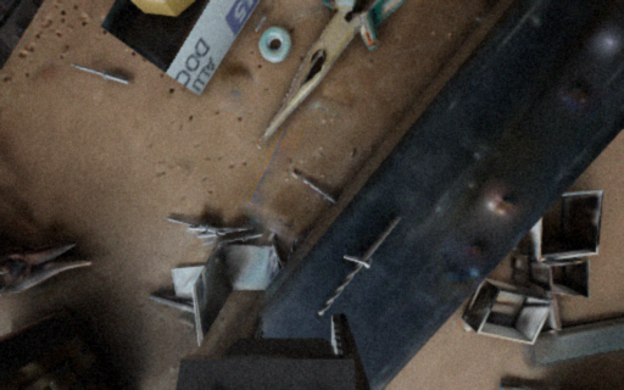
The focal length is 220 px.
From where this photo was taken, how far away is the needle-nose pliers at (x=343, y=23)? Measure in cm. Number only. 16.2
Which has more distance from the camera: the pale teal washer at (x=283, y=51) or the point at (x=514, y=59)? pale teal washer at (x=283, y=51)
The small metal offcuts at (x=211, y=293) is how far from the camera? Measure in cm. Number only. 16.9
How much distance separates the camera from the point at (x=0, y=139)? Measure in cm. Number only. 18.3
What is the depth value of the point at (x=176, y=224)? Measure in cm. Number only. 19.1
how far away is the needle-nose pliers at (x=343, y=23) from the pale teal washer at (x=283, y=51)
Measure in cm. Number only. 4.9
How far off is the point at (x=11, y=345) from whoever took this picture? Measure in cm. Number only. 16.3
